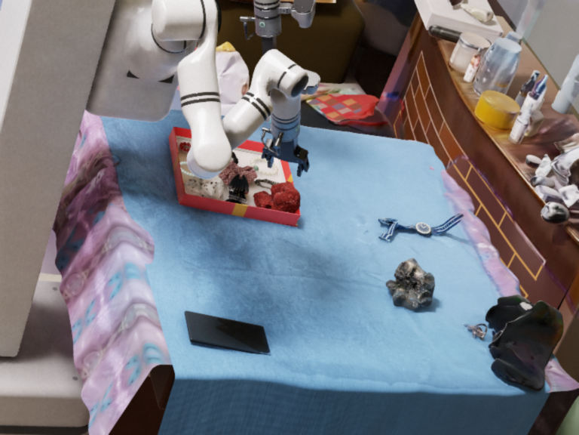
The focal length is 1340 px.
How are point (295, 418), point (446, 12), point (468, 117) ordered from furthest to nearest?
point (446, 12) > point (468, 117) > point (295, 418)

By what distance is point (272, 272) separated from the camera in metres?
2.740

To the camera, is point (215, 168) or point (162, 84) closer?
point (215, 168)

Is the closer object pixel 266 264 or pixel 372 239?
pixel 266 264

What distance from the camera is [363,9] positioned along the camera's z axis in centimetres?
409.3

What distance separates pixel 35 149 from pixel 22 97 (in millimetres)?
123

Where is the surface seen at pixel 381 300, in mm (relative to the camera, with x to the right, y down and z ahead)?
(192, 173, 2787)

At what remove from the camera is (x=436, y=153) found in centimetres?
365.5

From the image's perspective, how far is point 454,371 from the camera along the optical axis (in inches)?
104.35

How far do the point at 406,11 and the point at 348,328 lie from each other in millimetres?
1655

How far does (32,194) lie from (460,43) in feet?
4.592

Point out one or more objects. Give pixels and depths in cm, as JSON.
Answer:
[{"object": "black crumpled cloth", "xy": [515, 358], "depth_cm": 270.8}, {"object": "black plastic hair clip", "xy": [235, 181], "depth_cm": 290.9}, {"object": "watch", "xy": [454, 220], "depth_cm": 303.0}, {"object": "clear jar", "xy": [495, 67], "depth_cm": 346.7}, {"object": "glue bottle", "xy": [519, 124], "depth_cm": 334.0}]

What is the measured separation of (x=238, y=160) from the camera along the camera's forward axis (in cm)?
304.0

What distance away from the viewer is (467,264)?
118.11 inches

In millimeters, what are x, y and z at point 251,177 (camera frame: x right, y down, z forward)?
(-84, -89, 2945)

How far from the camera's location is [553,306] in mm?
3150

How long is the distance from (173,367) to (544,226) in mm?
1134

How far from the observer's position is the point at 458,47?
11.796 ft
